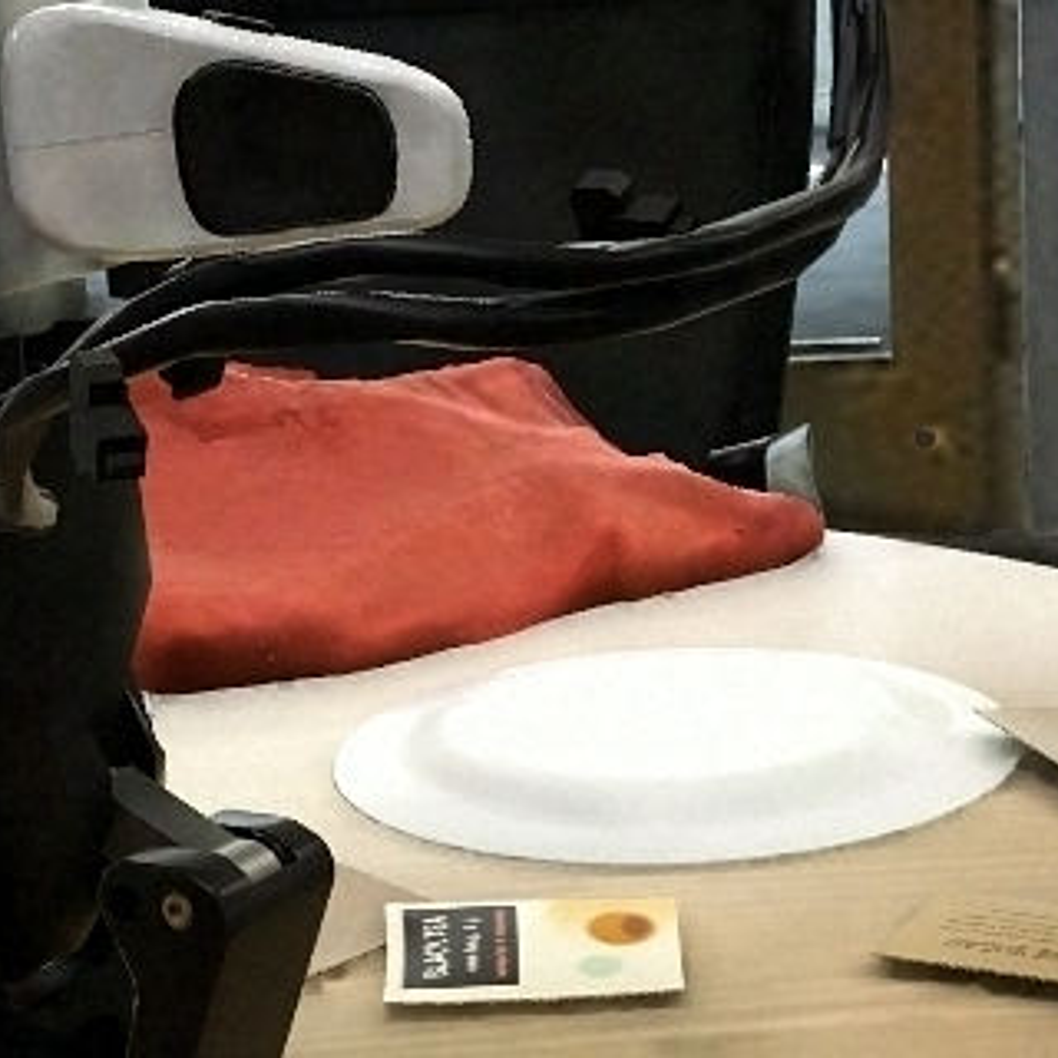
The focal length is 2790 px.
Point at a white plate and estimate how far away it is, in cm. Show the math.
Location: (689, 762)
Edges: (333, 757), (1020, 757)
Apparent size = 1020 - 333 = 687 px
Physical size ≈ 18.9 cm
Depth = focal length × physical size / apparent size = 2790 × 18.9 / 687 = 76.8 cm
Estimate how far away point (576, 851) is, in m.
0.699
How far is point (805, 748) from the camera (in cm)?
73.8
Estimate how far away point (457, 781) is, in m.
0.745
